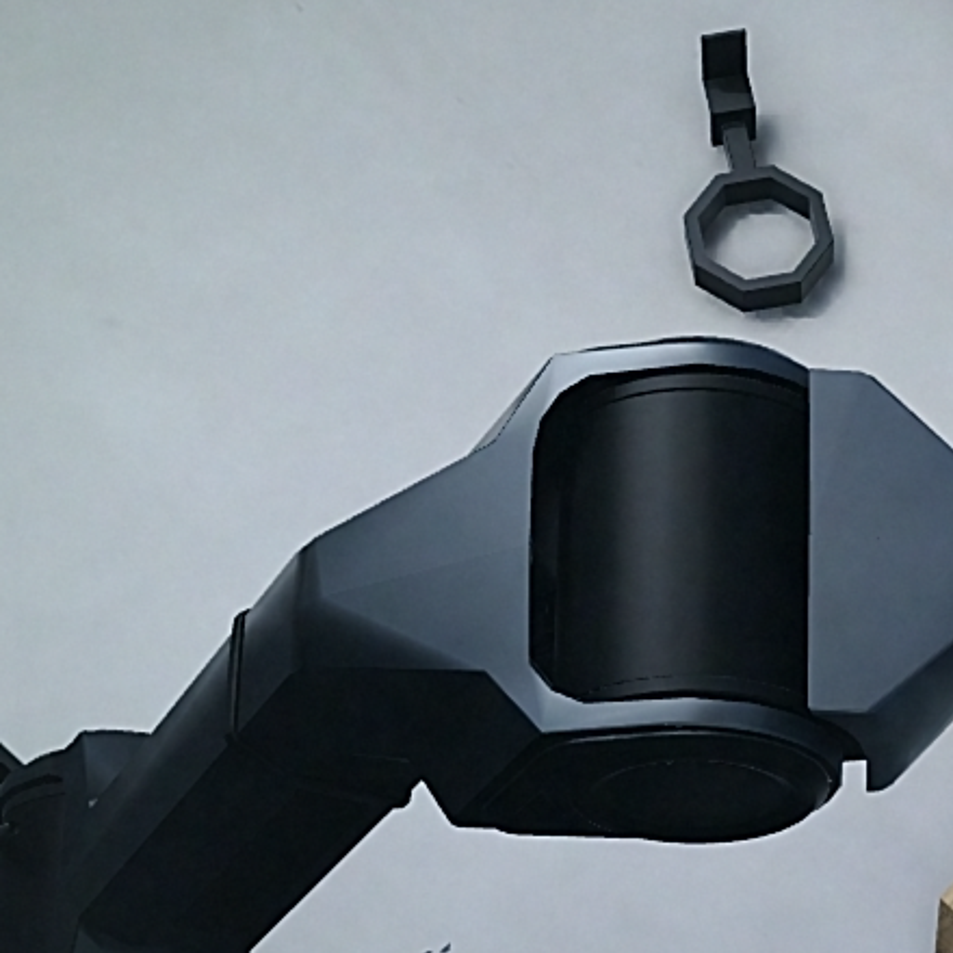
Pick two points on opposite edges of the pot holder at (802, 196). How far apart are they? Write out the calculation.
Physical size ≈ 9.8 cm
Edge pixels: (713, 32), (774, 307)
Apparent size = sqrt((774 - 713)^2 + (307 - 32)^2) = 282 px
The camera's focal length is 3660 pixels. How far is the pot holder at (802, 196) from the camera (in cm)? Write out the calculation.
Distance from the camera = focal length * physical size / apparent size = 3660 * 9.8 / 282 = 127.2 cm
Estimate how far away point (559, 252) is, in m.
1.274
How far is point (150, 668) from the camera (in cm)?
119.9
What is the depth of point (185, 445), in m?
1.238
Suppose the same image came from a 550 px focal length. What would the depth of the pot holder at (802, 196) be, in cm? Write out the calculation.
Distance from the camera = focal length * physical size / apparent size = 550 * 9.8 / 282 = 19.1 cm
